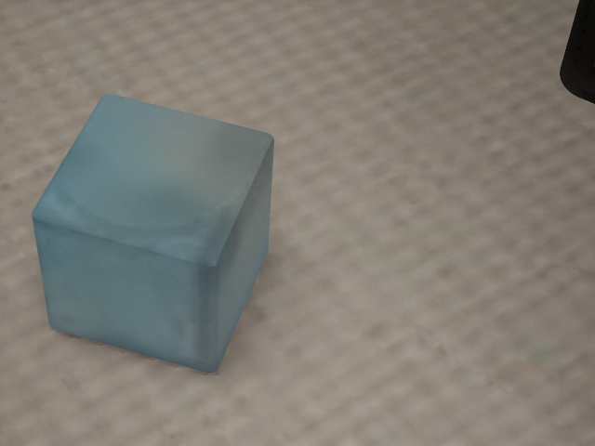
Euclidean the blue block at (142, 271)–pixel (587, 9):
5.5 in
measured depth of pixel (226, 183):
13.0 in
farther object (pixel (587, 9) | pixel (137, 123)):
pixel (137, 123)
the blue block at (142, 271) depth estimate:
12.8 in
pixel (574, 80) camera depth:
9.6 in
